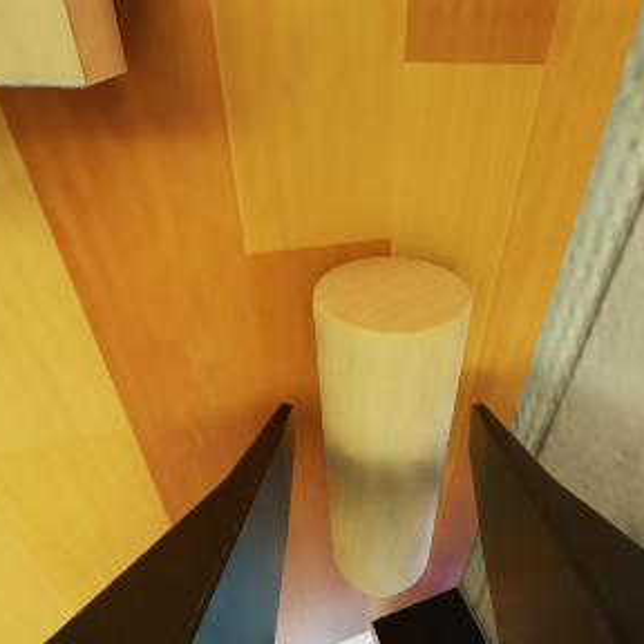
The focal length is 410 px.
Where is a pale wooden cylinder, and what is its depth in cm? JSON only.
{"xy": [372, 434], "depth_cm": 7.7}
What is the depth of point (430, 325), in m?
0.07
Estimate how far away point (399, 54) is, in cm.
7.0
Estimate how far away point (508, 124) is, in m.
0.08
